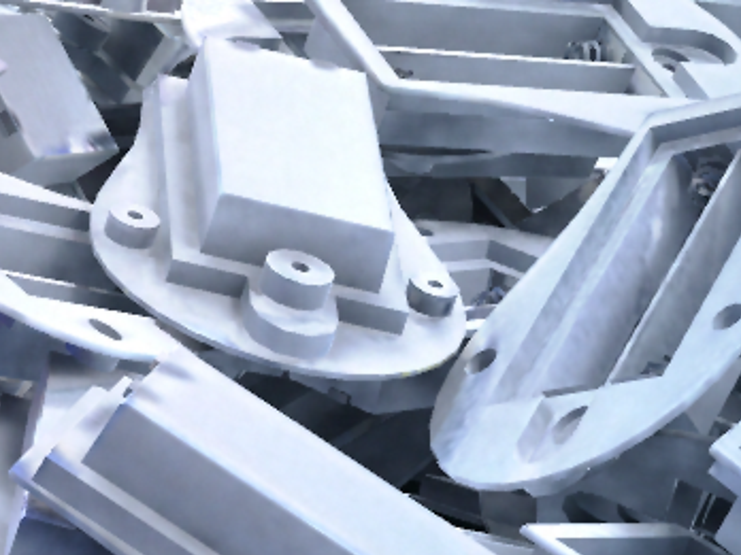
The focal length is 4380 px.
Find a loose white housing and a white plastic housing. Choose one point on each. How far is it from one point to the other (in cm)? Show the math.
Loose white housing: at (254, 226), depth ≈ 60.8 cm
White plastic housing: at (639, 249), depth ≈ 62.9 cm
Difference across the image ≈ 5.5 cm
Depth difference = 62.9 - 60.8 = 2.1 cm
Straight-line distance = √(difference across the image² + depth difference²) = √(5.5² + 2.1²) = 5.9 cm
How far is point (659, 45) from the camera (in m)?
0.710
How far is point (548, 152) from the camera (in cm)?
68.9
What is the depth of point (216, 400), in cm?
54.2
